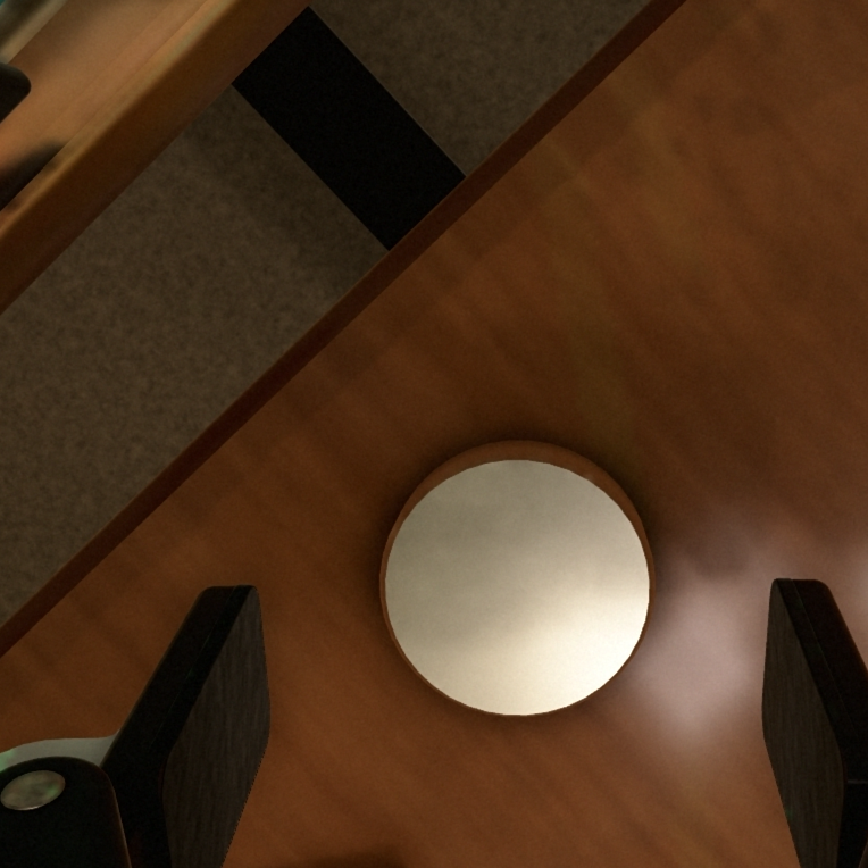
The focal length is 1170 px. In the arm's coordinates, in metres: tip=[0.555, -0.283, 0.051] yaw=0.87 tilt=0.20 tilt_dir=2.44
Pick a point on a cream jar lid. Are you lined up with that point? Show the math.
Cream jar lid: pixel (558, 591)
Going straight down, the gripper lands at: (519, 594)
Error right in the picture ≈ 0.005 m
Error up in the picture ≈ 0.000 m
Picture right, in the arm's axes = (cos(yaw), sin(yaw)) = (cos(0.87), sin(0.87)) = (0.645, 0.764)
Picture up, in the arm's axes = (-sin(yaw), cos(yaw)) = (-0.764, 0.645)
Move = error right × picture right + error up × picture up = 0.005 × (0.645, 0.764) + 0.000 × (-0.764, 0.645) = (0.003, 0.004) m
New position = tip + move = (0.555, -0.283) + (0.003, 0.004) = (0.558, -0.279) m
Distance to move = √(0.003² + 0.004²) = 0.005 m
Lined up (within 0.02 m)? 0.005 < 0.02, so yes
